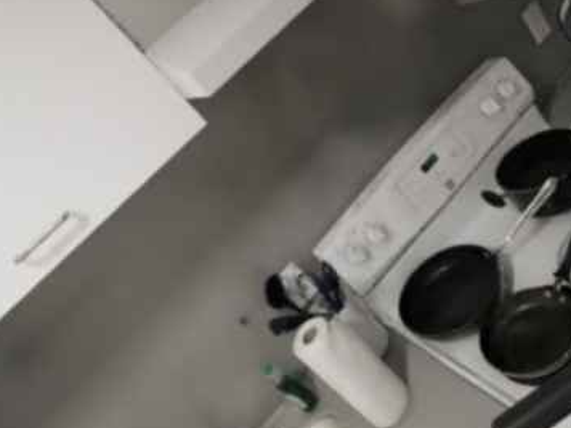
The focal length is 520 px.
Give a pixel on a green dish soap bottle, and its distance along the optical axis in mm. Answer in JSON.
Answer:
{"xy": [300, 401], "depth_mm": 1288}

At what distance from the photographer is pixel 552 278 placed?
43.32 inches

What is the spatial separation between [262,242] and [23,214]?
0.600 m

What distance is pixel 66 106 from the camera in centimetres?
80.3

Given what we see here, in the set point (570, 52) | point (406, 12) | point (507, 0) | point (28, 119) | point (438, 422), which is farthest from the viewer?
point (570, 52)

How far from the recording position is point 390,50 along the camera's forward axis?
1325mm

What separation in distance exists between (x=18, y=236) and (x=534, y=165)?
121.1 centimetres

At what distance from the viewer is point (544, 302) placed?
104.4 centimetres

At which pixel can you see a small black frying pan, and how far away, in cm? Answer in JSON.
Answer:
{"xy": [526, 339], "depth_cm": 102.1}

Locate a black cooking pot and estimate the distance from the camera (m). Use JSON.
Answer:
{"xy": [512, 170], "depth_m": 1.335}

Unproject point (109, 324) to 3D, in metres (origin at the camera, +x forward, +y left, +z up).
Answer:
(1.206, 0.391, -0.247)

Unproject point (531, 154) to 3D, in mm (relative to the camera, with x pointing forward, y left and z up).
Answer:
(1328, -660, 159)

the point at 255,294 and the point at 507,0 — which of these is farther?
the point at 507,0

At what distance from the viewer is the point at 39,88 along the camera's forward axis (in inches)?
30.96

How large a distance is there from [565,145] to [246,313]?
36.35 inches

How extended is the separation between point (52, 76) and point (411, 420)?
3.067 feet

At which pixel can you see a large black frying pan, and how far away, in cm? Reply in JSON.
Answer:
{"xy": [462, 306], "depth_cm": 119.7}

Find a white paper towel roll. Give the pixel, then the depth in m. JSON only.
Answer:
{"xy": [384, 407], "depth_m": 1.088}

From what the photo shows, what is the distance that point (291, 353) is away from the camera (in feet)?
4.570

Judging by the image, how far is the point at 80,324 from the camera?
118.4 centimetres

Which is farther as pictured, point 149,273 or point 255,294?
point 255,294

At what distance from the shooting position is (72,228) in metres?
0.839
